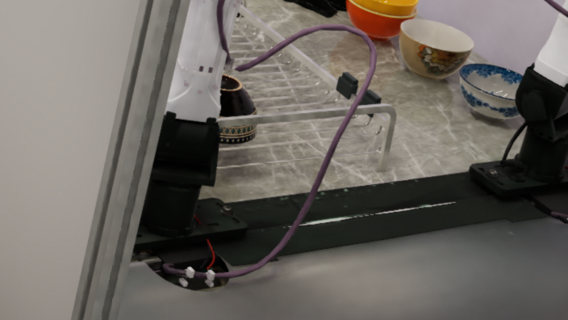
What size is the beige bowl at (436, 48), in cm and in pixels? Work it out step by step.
Physical size ≈ 10.5 cm
Opposite edges: (399, 39), (465, 61)
Apparent size = √((465 - 399)² + (61 - 39)²) = 70 px
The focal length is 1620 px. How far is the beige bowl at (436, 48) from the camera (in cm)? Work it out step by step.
Depth = focal length · physical size / apparent size = 1620 · 10.5 / 70 = 243.0 cm
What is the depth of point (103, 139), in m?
1.41
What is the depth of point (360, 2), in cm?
256.1
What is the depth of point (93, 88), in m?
1.42
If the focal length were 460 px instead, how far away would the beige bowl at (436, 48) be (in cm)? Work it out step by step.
Depth = focal length · physical size / apparent size = 460 · 10.5 / 70 = 69.0 cm
